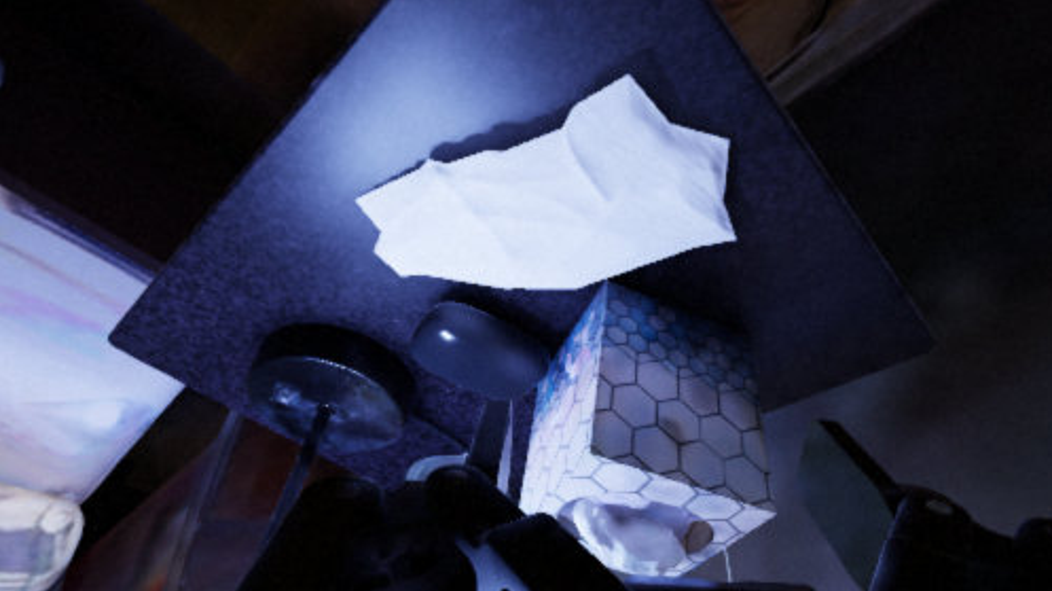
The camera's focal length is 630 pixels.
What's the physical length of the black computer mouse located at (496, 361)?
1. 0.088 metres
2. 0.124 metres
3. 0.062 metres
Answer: 1
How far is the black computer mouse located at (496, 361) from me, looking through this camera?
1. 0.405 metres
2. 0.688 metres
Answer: 1
